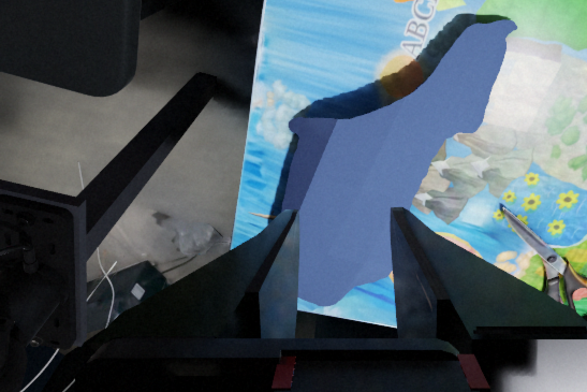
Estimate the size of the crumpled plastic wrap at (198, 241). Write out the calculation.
Physical size ≈ 9.5 cm
Endpoints: (184, 225), (208, 251)
Apparent size = √((208 − 184)² + (251 − 225)²) = 35 px
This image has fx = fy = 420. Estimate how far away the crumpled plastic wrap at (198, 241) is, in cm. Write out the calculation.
Depth = focal length × physical size ÷ apparent size = 420 × 9.5 ÷ 35 = 114.0 cm
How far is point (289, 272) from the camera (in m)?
0.123
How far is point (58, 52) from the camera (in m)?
0.443
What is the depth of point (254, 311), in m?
0.087
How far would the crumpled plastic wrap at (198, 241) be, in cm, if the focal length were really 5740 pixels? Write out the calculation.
Depth = focal length × physical size ÷ apparent size = 5740 × 9.5 ÷ 35 = 1558.0 cm
